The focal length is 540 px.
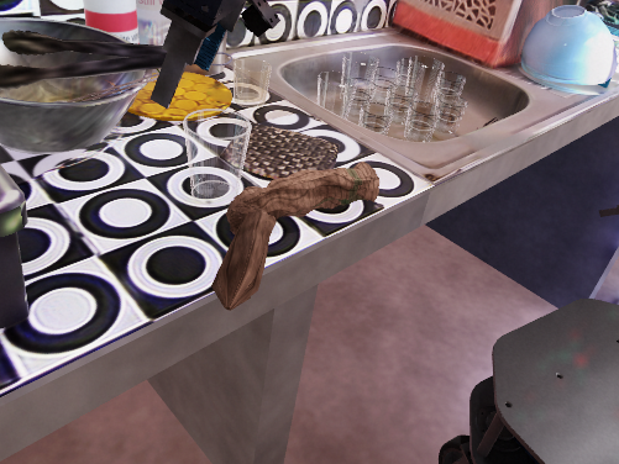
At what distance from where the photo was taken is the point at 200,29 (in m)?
0.39

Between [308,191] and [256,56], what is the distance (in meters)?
0.54

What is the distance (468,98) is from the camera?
1.14 metres

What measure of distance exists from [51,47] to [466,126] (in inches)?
29.07

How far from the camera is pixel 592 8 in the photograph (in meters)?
1.26

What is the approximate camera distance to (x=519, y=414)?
91.0cm

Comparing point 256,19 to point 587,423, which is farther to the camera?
point 587,423

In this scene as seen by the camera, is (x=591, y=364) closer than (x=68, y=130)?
No

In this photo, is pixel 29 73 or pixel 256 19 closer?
pixel 256 19

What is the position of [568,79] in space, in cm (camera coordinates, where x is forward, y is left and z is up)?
(107.5, -53.1, 31.4)

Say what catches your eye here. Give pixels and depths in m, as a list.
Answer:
- bent brown roll [311, 185]: 0.554 m
- clear cup [226, 132]: 0.593 m
- white bottle [116, 0]: 0.726 m

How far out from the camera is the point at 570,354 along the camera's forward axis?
103.4 cm

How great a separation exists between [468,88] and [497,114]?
3.61 inches

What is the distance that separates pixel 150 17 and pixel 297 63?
314 mm

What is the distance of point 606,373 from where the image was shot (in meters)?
1.01

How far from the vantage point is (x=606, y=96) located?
107.5cm

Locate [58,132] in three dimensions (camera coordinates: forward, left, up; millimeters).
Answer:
(582, 273, 109)

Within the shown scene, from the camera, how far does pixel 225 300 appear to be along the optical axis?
0.45 metres
